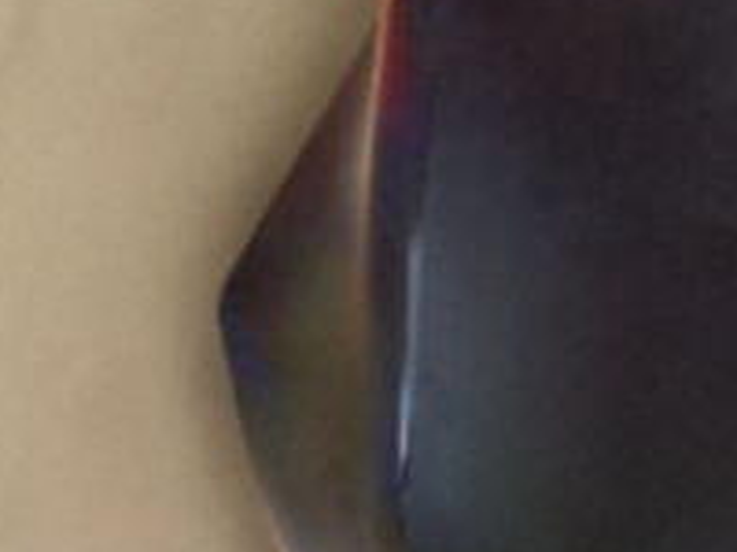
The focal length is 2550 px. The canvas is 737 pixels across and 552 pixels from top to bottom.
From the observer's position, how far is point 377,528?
7.89 inches

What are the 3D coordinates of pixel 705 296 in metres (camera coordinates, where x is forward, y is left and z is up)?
(0.186, -0.024, -0.001)

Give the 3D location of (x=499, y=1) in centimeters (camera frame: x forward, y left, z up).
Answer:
(18.8, -1.0, 2.0)

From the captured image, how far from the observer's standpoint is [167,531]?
0.224 m

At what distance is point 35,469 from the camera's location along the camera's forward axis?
0.222 meters

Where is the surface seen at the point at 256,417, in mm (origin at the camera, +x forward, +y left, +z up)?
(214, 9, -12)

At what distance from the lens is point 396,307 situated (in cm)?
19.3

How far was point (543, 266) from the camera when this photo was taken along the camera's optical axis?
188mm

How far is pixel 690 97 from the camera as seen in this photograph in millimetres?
185

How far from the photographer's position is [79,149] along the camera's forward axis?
0.219 meters

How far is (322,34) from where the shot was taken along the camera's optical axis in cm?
22.0

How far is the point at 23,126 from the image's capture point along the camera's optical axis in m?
0.218
